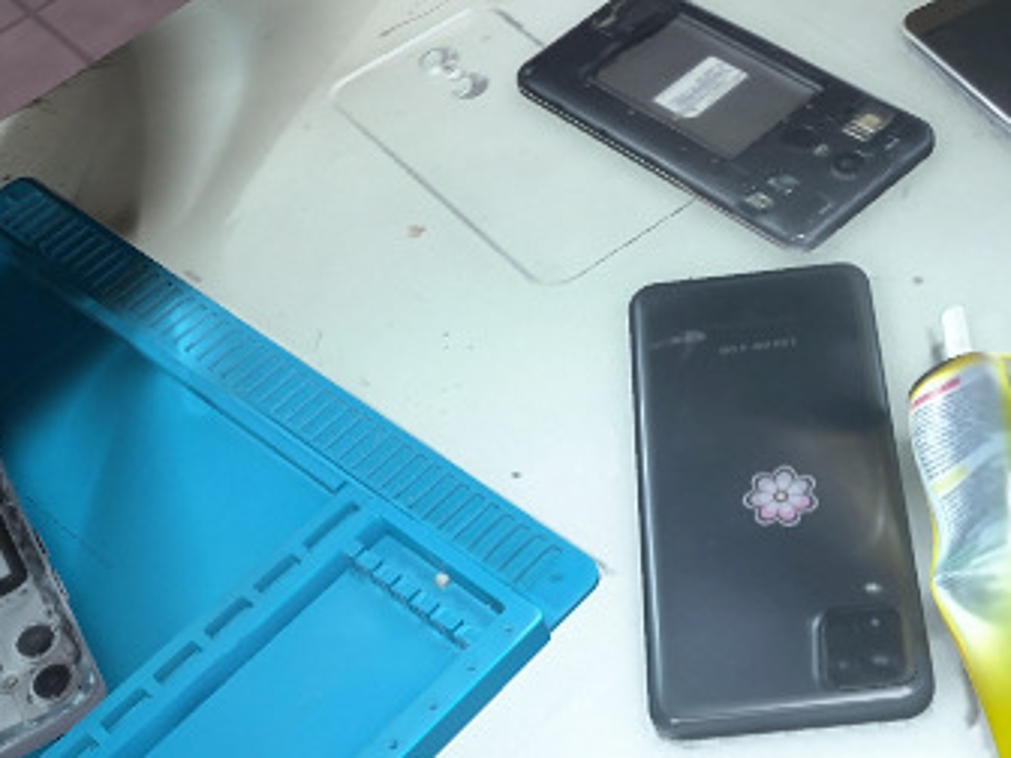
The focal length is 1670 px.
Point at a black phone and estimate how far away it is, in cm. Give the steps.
Pixel: (741, 389)
Edges: (638, 514), (901, 488)
Apparent size = √((901 - 638)² + (514 - 488)²) = 264 px
Real size ≈ 7.6 cm
Depth = focal length · real size / apparent size = 1670 · 7.6 / 264 = 48.1 cm
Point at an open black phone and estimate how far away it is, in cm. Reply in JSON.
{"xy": [774, 103], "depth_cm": 58.2}
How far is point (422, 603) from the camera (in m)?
0.469
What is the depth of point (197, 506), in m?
0.511
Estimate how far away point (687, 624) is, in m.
0.456
